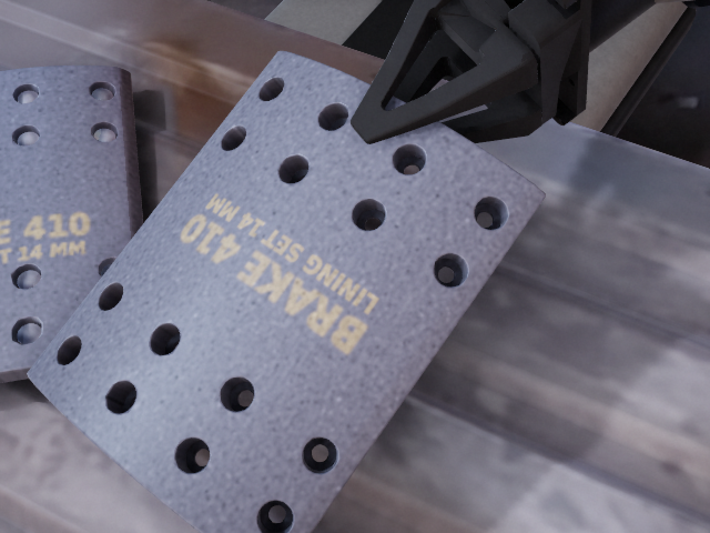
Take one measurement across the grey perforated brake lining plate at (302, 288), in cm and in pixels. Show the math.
Real size ≈ 19.1 cm
Edges: (143, 486), (422, 126)
Size in the image = √((422 - 143)² + (486 - 126)²) = 455 px
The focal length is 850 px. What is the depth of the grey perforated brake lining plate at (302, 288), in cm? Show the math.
Distance from the camera = focal length × real size / size in the image = 850 × 19.1 / 455 = 35.7 cm
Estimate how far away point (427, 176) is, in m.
0.367
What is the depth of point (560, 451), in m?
0.418
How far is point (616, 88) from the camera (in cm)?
109.4
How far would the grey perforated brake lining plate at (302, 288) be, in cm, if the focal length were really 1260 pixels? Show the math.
Distance from the camera = focal length × real size / size in the image = 1260 × 19.1 / 455 = 52.9 cm
